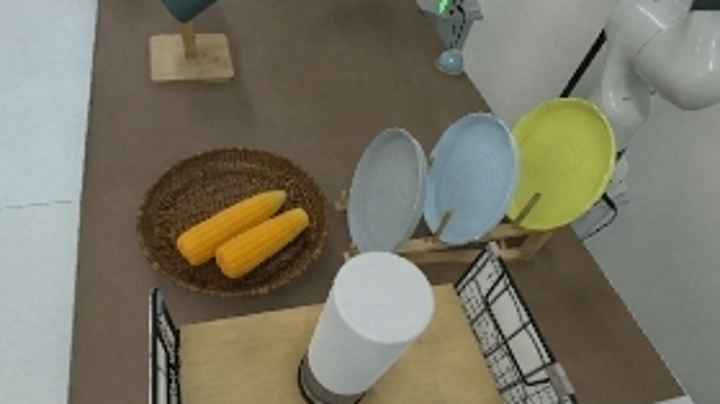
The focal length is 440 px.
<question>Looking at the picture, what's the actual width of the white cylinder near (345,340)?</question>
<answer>2 inches</answer>
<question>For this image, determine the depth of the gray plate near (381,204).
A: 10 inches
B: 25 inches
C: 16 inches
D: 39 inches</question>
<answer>B</answer>
